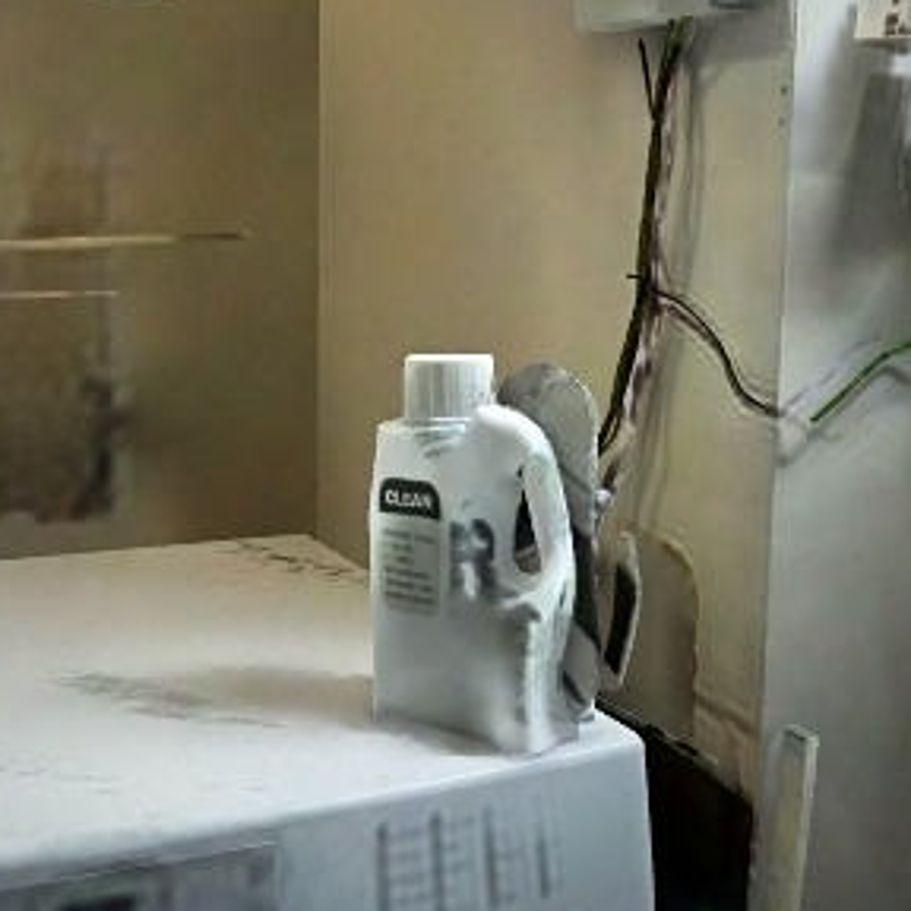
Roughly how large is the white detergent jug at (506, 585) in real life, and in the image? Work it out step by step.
Real span ~ 22.4 cm
Edge pixels: (506, 379), (506, 749)
Apparent span = 749 - 379 = 370 px
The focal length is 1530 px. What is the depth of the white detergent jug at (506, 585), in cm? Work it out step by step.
Depth = focal length * real span / apparent span = 1530 * 22.4 / 370 = 92.6 cm
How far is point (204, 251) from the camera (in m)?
1.706
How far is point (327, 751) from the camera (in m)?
0.916
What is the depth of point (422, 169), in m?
1.496
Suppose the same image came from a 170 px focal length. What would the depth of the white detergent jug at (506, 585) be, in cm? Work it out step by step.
Depth = focal length * real span / apparent span = 170 * 22.4 / 370 = 10.3 cm
